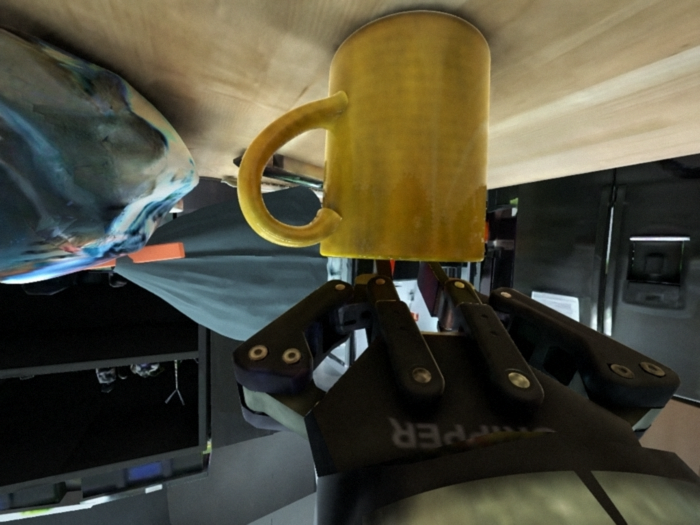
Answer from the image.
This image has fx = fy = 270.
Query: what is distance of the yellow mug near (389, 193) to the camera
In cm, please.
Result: Close to 11.0 centimetres.
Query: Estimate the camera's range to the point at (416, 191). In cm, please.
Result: Somewhere near 10.9 centimetres.
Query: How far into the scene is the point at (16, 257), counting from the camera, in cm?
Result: I'd estimate 13.0 centimetres.
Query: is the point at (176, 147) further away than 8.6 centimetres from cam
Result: Yes
